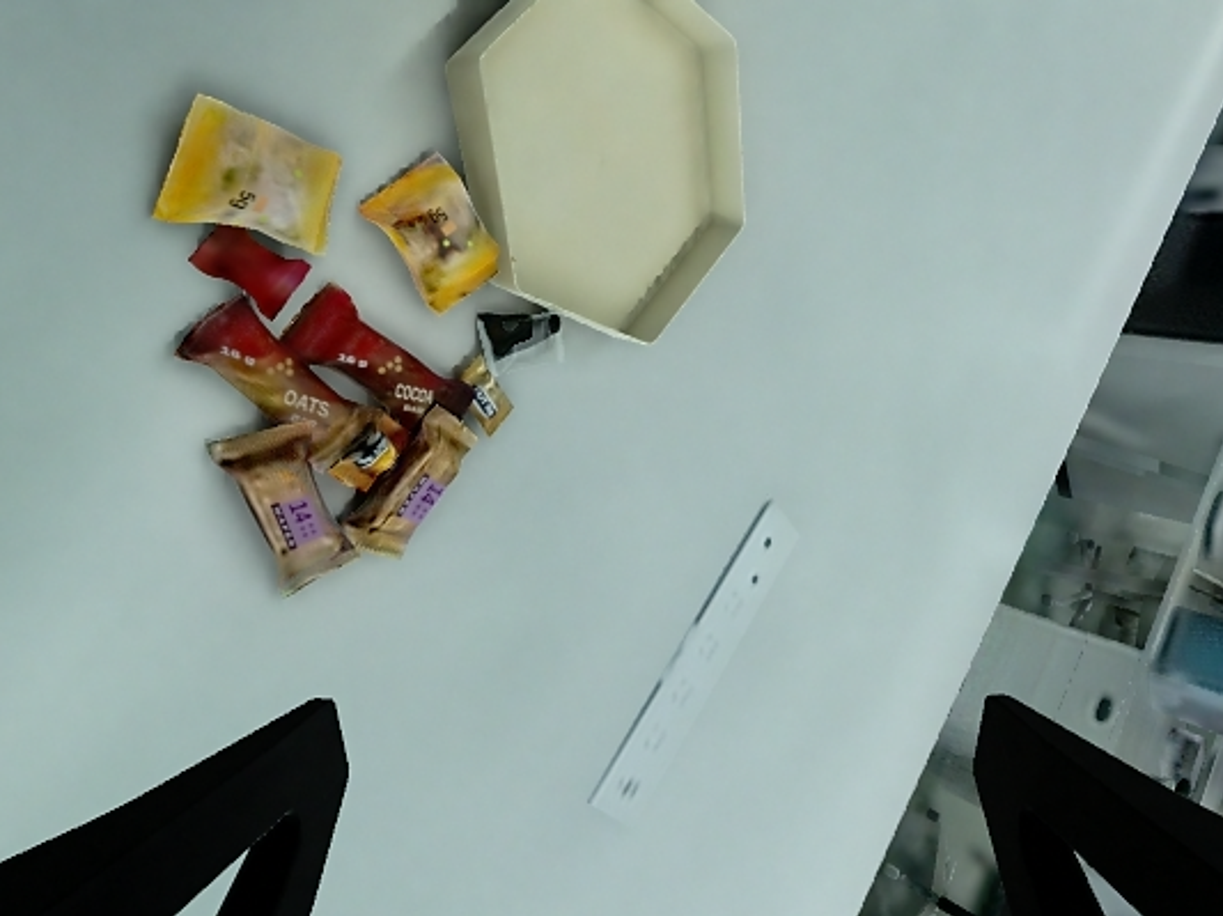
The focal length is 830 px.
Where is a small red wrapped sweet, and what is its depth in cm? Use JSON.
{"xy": [228, 246], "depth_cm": 35.9}
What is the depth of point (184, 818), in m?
0.080
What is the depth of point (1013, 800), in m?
0.104
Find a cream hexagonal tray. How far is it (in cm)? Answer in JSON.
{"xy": [609, 148], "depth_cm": 50.6}
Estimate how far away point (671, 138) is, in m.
0.542
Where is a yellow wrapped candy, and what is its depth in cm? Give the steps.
Pixel: (453, 269)
Opposite edges: (399, 180), (477, 287)
Span in pixels = sqrt((477 - 399)^2 + (287 - 180)^2) = 132 px
True span: about 6.5 cm
Distance from the camera = focal length * true span / span in pixels = 830 * 6.5 / 132 = 40.9 cm
